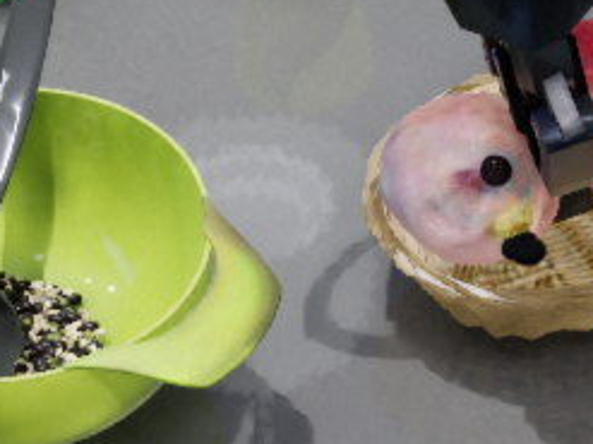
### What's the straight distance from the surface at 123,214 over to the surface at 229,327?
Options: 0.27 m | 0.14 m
0.14 m

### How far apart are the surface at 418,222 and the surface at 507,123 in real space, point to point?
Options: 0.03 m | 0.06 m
0.06 m

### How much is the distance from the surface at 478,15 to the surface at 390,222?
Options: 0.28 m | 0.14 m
0.14 m

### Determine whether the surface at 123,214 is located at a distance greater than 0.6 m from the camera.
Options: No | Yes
Yes

